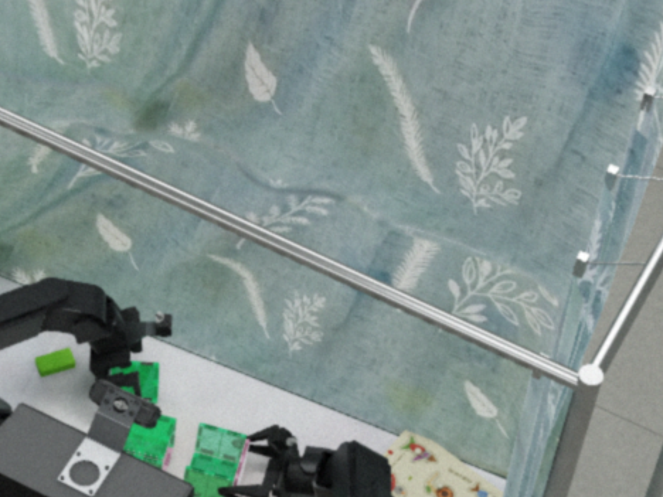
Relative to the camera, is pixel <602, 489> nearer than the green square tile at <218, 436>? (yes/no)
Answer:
no
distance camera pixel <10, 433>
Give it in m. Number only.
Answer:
3.73
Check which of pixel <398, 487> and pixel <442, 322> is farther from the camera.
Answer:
pixel <398, 487>
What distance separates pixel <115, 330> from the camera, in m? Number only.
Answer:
4.30
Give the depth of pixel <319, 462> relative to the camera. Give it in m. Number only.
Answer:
4.27
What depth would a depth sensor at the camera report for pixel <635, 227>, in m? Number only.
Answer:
5.69
